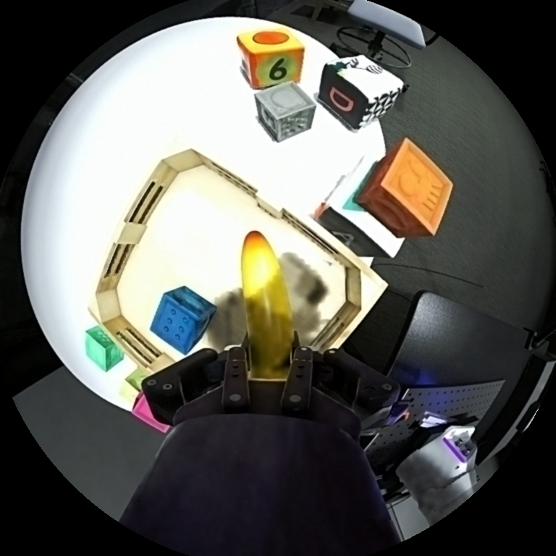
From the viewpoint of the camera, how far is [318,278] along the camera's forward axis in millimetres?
243

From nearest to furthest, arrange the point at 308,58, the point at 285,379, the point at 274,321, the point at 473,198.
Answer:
the point at 285,379 → the point at 274,321 → the point at 308,58 → the point at 473,198

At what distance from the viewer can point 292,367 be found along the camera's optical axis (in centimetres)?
10.0

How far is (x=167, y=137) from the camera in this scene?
22.3 centimetres

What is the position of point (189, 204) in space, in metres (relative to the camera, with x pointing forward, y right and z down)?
(0.232, -0.115, -0.096)

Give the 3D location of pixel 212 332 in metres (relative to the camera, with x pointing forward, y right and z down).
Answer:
(0.253, -0.088, 0.073)

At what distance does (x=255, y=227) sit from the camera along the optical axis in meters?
0.236

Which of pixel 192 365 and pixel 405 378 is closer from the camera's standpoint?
pixel 192 365

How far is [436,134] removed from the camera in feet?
2.798

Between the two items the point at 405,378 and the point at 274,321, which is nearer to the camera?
the point at 274,321

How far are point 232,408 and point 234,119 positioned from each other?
12.65 inches

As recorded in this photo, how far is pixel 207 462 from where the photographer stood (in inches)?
1.06

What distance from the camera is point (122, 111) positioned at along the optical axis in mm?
210

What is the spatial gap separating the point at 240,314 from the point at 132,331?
18.1 cm

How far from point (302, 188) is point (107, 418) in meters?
1.294

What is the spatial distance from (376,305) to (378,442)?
2.768ft

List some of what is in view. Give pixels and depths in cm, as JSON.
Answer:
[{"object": "blue cube", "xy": [184, 318], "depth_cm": 19.8}, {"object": "grey block", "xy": [285, 121], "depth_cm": 18.5}, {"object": "yellow banana", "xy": [276, 351], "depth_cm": 13.8}, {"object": "orange block", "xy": [392, 201], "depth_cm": 11.9}, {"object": "black white block", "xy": [357, 229], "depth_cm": 16.3}]

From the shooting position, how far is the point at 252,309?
0.138m
